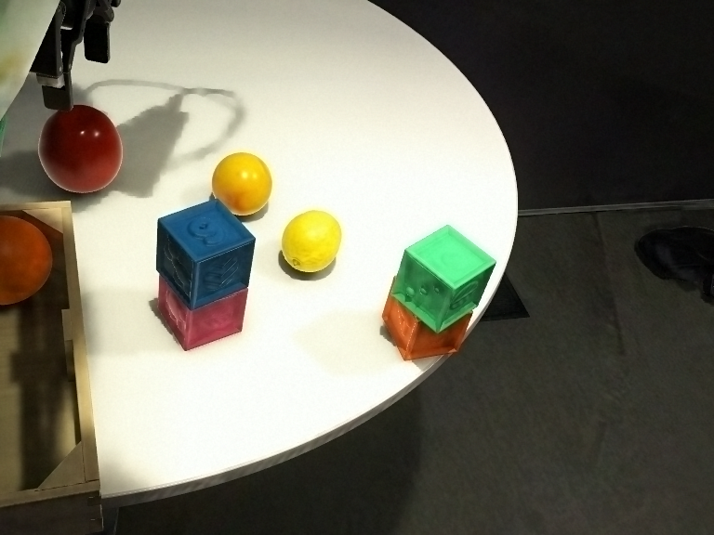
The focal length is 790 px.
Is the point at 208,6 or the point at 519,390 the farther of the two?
the point at 519,390

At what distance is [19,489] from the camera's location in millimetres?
533

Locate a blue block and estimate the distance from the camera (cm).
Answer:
(188, 238), 59.6 cm

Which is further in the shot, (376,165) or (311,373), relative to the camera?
(376,165)

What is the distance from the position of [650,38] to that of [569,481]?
1034mm

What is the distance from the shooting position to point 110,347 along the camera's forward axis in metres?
0.639

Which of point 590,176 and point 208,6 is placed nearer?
point 208,6

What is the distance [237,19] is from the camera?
1.079 metres

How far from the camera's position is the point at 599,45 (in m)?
1.820

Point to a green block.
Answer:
(439, 283)

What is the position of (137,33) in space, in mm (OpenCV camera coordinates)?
(-278, -295, 1004)

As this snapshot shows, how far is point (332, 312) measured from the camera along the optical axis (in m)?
0.712

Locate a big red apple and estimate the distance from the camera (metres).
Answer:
(82, 149), 0.724 metres

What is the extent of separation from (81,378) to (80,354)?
0.022 meters

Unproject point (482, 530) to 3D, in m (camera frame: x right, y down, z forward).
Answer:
(0.226, 0.474, 1.428)

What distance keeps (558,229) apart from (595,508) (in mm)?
865

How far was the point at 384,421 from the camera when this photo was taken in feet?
5.152

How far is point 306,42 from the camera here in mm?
1069

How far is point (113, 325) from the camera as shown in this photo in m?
0.656

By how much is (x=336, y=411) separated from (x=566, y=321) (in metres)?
1.356

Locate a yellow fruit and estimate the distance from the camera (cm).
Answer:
(323, 231), 71.4 cm
